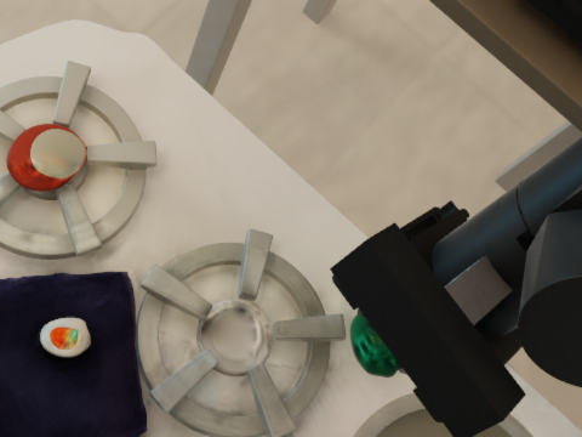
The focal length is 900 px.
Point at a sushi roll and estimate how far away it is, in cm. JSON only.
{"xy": [73, 347], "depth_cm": 55.0}
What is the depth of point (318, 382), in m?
0.597
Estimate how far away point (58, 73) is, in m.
0.643
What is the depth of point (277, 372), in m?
0.599
